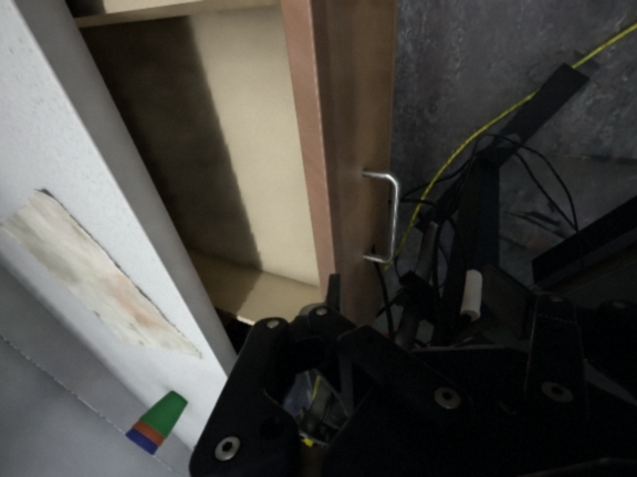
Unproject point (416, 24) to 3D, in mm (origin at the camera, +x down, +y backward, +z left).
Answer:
(-602, -790, -279)

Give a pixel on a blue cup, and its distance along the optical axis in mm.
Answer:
[150, 448], 638 mm

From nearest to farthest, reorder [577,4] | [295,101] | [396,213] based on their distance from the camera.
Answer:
1. [295,101]
2. [396,213]
3. [577,4]

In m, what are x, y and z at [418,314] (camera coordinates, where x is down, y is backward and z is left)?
(0.076, -0.281, -0.101)

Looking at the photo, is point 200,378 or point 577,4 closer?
point 200,378

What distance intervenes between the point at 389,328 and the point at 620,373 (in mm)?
169

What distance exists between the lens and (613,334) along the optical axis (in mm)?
94

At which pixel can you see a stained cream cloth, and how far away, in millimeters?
(38, 215), 401 millimeters

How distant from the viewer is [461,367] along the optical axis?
0.08m

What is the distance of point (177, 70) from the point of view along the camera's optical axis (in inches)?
14.29

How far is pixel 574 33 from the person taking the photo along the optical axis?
2.133 feet

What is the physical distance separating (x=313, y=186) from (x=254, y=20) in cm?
19.9

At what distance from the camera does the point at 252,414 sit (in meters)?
0.07

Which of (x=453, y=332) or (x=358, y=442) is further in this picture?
(x=453, y=332)

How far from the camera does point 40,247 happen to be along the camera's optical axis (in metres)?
0.49

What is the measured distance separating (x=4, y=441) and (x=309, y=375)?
764 millimetres

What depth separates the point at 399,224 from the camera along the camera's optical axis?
1190 millimetres

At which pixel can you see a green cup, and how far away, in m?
[170,406], 0.688 m

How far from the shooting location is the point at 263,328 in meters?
0.11

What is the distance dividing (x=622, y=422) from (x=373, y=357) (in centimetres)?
5.7
